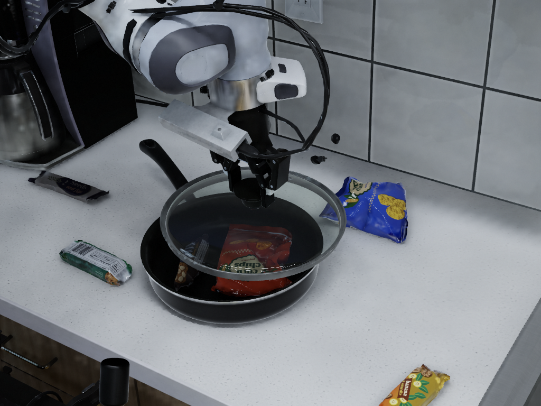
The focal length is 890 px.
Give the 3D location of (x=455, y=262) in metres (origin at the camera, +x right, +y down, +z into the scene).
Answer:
(0.289, 0.093, 1.393)

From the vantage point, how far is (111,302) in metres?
1.339

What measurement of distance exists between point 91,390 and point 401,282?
0.487 meters

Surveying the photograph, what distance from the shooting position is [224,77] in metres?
1.127

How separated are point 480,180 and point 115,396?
3.154 ft

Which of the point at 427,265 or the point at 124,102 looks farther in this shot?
the point at 124,102

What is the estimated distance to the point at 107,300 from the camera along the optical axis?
1342mm

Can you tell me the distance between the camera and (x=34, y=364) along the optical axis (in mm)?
1404

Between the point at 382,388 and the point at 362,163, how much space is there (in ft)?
1.859

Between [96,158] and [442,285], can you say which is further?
[96,158]

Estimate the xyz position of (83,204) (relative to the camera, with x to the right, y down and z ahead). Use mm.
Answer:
(-328, 3, 1560)

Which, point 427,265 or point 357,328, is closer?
point 357,328

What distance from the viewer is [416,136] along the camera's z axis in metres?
1.559

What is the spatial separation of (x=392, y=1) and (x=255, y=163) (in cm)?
41.6

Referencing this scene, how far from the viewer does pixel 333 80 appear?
1.597 m

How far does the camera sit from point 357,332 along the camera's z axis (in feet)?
4.158

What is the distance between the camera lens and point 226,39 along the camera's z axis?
41.92 inches

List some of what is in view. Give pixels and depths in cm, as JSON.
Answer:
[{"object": "orange snack bar", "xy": [416, 389], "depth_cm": 113.8}, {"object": "blue chip bag", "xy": [375, 209], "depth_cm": 143.9}]
